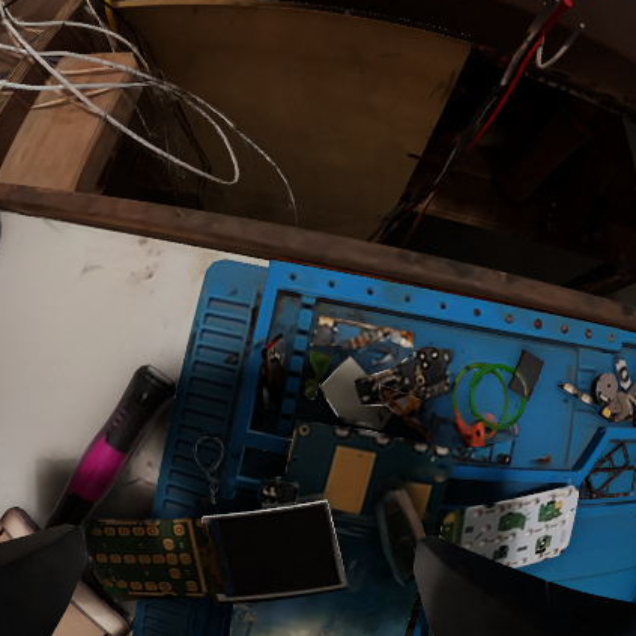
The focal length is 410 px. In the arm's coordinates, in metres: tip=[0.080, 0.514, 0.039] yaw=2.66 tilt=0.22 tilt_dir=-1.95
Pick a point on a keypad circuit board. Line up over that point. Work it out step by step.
Keypad circuit board: at (218, 566)
Spot straight below the gripper: (263, 501)
Offset right in the image ≈ -0.017 m
Offset up in the image ≈ -0.028 m
Image right, in the arm's axes = (cos(yaw), sin(yaw)) = (cos(2.66), sin(2.66)) = (-0.886, 0.463)
Image up, in the arm's axes = (-sin(yaw), cos(yaw)) = (-0.463, -0.886)
Move = offset right × image right + offset up × image up = -0.017 × (-0.886, 0.463) + (-0.028) × (-0.463, -0.886) = (0.028, 0.017) m
Goal = tip + move = (0.080, 0.514) + (0.028, 0.017) = (0.108, 0.531) m
Distance to move = √(0.028² + 0.017²) = 0.033 m
Already lined up (within 0.02 m)? 0.033 ≥ 0.02, so no
